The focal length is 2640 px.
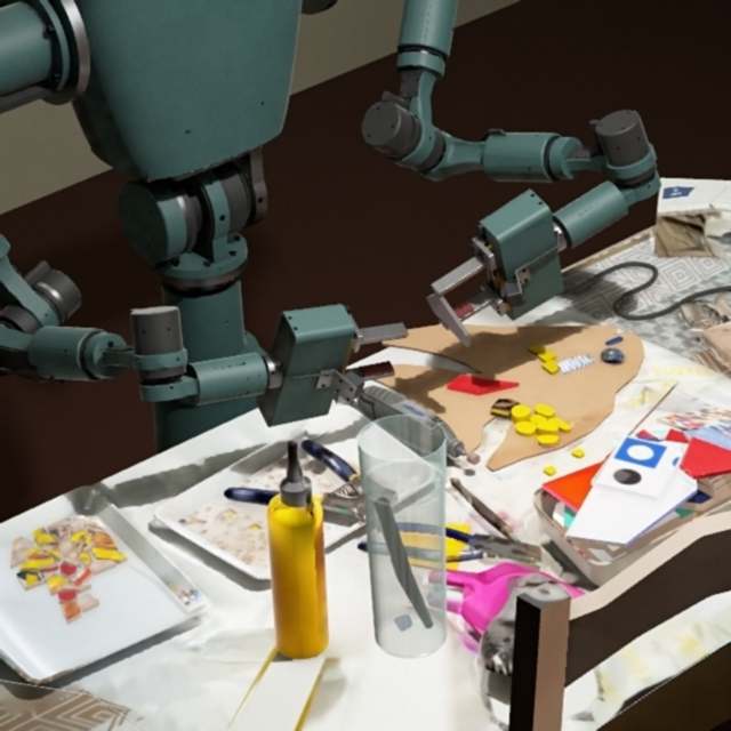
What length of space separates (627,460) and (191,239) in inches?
26.32

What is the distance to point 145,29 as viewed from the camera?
3.065 metres

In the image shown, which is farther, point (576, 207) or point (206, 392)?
point (576, 207)

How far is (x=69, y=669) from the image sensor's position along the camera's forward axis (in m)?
2.719

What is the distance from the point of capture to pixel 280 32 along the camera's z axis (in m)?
3.202

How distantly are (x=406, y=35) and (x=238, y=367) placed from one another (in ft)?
1.871

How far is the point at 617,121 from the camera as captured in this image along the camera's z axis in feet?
10.184

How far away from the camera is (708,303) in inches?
131.79

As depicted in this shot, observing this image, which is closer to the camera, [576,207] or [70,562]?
[70,562]

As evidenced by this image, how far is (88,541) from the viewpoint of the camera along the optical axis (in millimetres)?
2941

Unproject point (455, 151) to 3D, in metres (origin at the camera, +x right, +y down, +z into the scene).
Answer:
(0.111, -0.265, 3.278)

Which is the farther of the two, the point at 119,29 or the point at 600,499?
the point at 119,29

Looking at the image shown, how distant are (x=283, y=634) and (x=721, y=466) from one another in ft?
1.735

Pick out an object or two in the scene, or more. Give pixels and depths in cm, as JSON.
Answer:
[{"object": "clear tall container", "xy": [388, 462], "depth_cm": 261.2}, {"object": "dotted tile", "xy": [651, 476], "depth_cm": 288.9}, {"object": "glass cutter", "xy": [486, 515], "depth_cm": 295.4}, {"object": "white tray", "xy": [127, 609], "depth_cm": 283.4}, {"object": "chair", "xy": [540, 656], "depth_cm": 235.6}]

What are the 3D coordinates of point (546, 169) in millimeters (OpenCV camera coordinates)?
(218, -236, 3188)

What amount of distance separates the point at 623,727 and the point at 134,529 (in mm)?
598

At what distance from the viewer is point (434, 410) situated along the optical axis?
3163mm

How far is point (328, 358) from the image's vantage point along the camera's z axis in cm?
294.4
